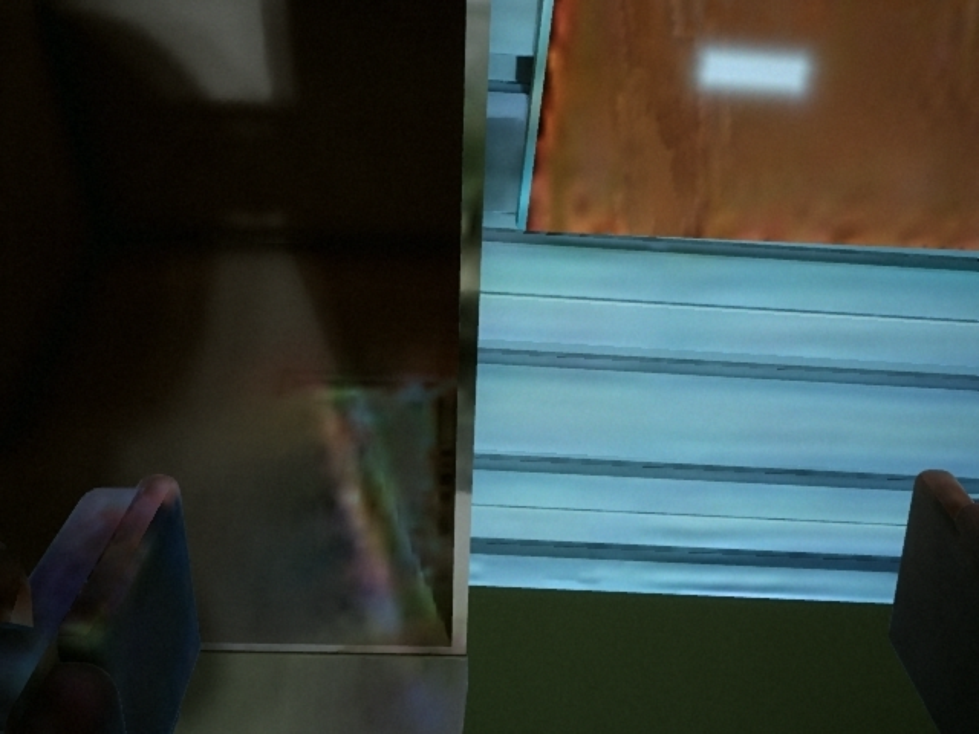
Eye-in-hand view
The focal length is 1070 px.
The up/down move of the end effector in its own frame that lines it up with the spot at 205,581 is 48 mm down.
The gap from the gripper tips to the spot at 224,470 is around 109 mm.
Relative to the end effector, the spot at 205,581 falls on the left.
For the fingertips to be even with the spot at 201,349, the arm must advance 117 mm.
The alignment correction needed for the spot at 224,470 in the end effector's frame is 61 mm to the left and 39 mm down.
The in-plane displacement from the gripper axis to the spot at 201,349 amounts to 73 mm to the left and 26 mm down.
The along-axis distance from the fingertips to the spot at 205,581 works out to 55 mm.
